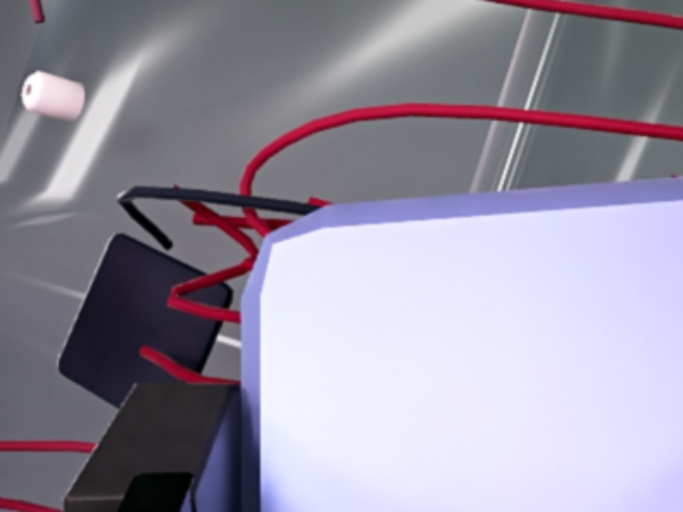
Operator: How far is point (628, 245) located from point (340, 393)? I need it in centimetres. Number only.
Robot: 2.5
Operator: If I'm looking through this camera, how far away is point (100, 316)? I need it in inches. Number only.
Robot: 6.6
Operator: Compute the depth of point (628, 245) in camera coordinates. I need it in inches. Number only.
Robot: 3.0
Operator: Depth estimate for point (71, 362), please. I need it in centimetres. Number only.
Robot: 16.8
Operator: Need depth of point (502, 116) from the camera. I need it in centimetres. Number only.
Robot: 12.7
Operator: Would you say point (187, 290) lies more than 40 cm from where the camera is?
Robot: no
